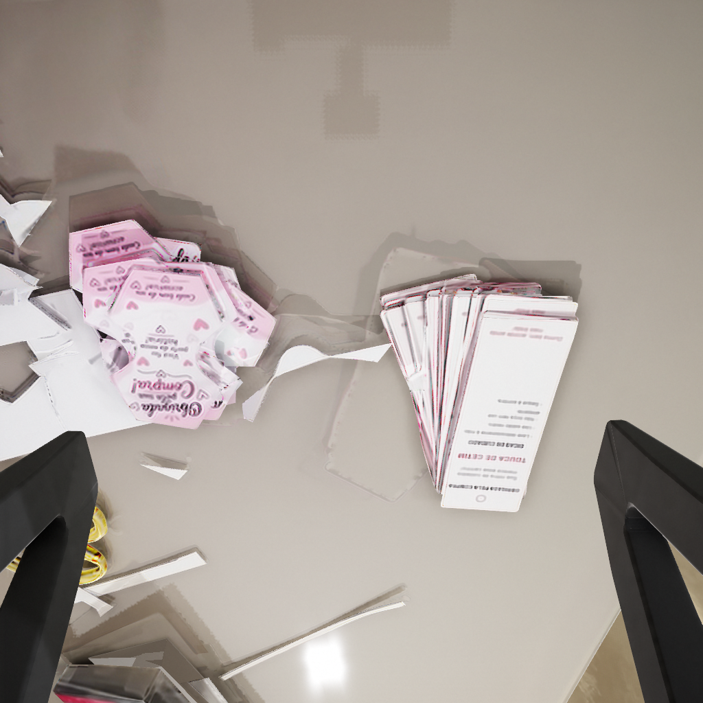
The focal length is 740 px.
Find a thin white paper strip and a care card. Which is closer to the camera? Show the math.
Thin white paper strip: pixel (249, 664), depth ≈ 49.0 cm
Care card: pixel (518, 382), depth ≈ 34.4 cm
Compare the depths: 34.4 < 49.0
Closer: care card
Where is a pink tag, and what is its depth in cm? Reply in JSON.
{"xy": [176, 333], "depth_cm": 32.3}
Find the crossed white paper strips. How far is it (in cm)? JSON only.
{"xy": [130, 579], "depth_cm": 44.1}
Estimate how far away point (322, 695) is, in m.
0.514
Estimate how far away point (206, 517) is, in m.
0.412
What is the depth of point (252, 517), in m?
0.411
